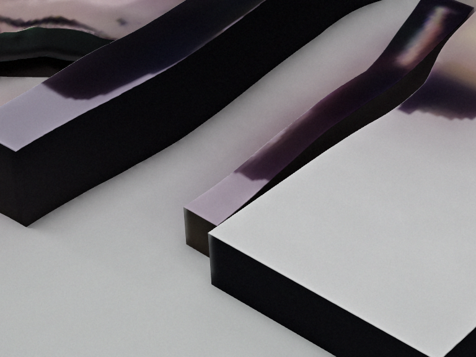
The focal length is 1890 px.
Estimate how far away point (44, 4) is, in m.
1.762
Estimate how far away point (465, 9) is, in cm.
175.1
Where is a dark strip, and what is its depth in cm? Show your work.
Pixel: (17, 149)
Endpoints: (138, 29), (195, 128)
Span in the image = √((195 - 138)² + (128 - 29)²) = 114 px
Real span ≈ 10.1 cm
Depth = focal length × real span / span in the image = 1890 × 10.1 / 114 = 167.4 cm
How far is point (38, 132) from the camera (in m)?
1.547
